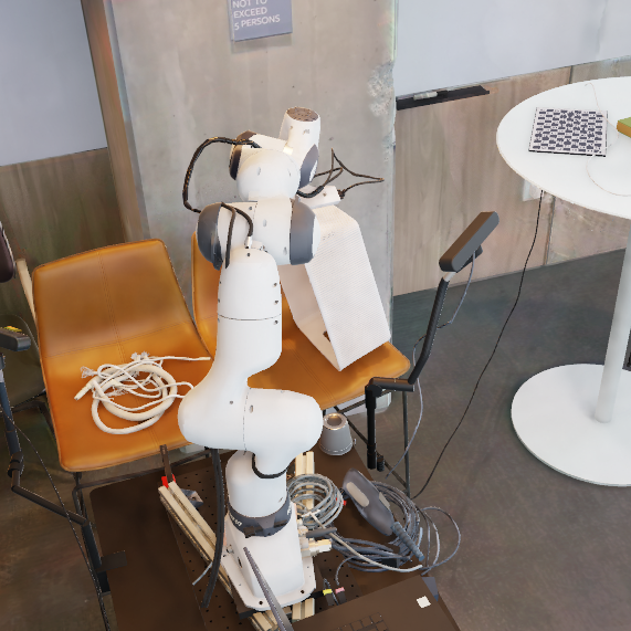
- Going by depth from the camera, is the surface at column 419, row 616 the nearer one relative to the calibration chart at column 589, row 129? Write 1 for yes and 0 for no.
- 1
- how far the calibration chart at column 589, row 129 from the surface at column 43, row 325
A rough figure will do.
- 1.6 meters.
- What is the depth value of the surface at column 565, row 439? A rough figure will do.
- 3.1 meters.
- Is the surface at column 313, row 296 in front of the surface at column 229, row 582, as seen from the camera? Write 1 for yes and 0 for no.
- 0
- Range to the surface at column 267, row 285? A rough figure will do.
- 1.5 meters.
- Need the farther of the surface at column 43, row 325 and the surface at column 355, row 470 from the camera.
- The surface at column 43, row 325.
